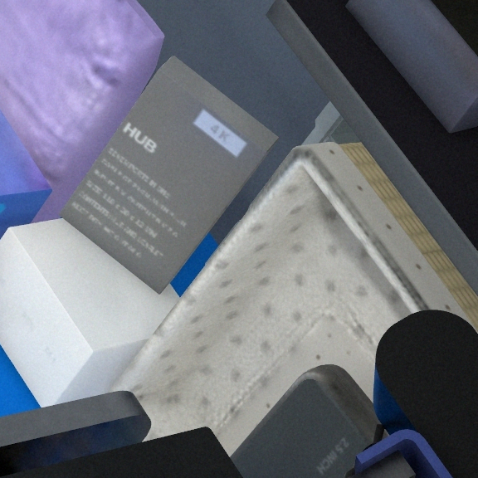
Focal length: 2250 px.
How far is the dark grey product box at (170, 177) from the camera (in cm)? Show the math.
True size ≈ 11.6 cm
Opposite edges: (113, 134), (220, 215)
Apparent size = √((220 − 113)² + (215 − 134)²) = 134 px
Distance from the camera = focal length × true size ÷ apparent size = 2250 × 11.6 ÷ 134 = 194.8 cm
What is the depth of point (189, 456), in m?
1.04
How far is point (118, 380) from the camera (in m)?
1.98
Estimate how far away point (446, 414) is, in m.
0.87
